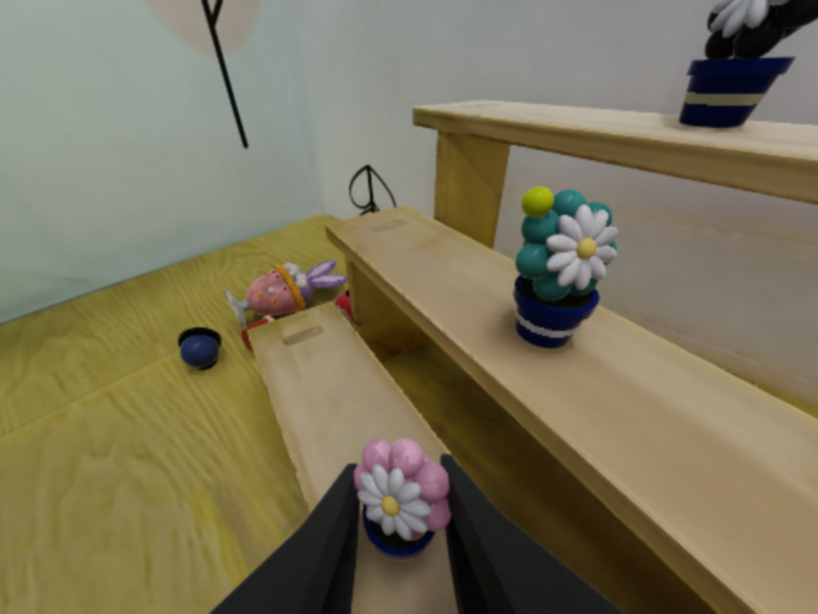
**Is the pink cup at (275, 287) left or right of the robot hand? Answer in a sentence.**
The side of the gripper that the pink cup at (275, 287) is on is the left.

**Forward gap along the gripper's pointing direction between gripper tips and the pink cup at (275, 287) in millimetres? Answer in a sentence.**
Ignoring sideways offset, the pink cup at (275, 287) is ahead of the fingertips along the approach axis by 190mm.

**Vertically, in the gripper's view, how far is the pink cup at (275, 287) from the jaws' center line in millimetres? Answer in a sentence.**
In the gripper frame, the vertical correction needed to align with the pink cup at (275, 287) is 16mm up.

